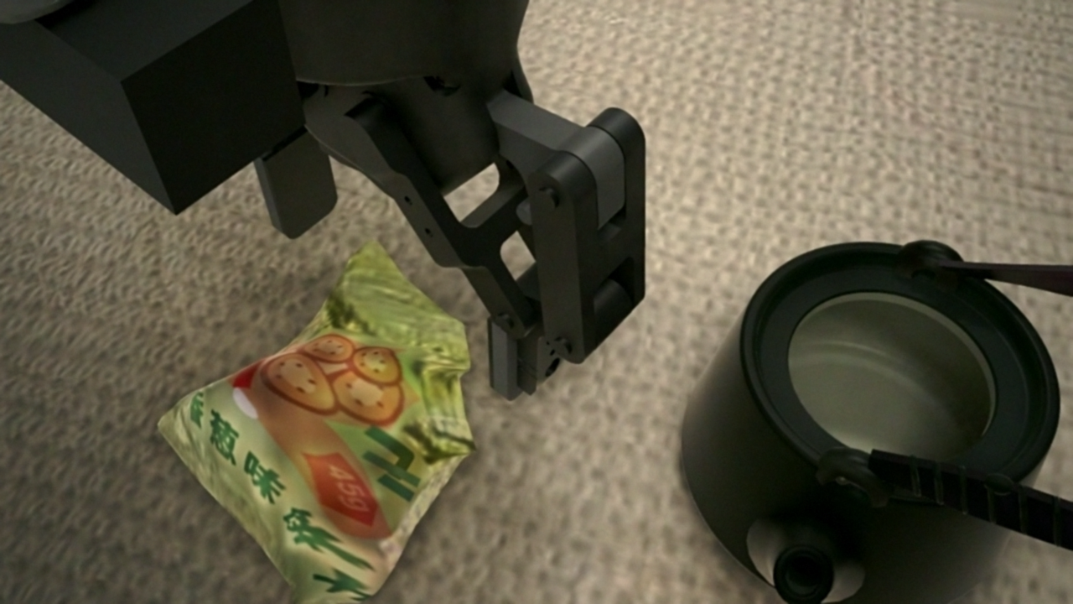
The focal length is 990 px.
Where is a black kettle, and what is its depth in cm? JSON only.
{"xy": [874, 408], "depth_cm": 29.7}
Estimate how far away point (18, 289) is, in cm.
32.7
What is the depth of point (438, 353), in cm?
28.9
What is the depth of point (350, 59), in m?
0.183
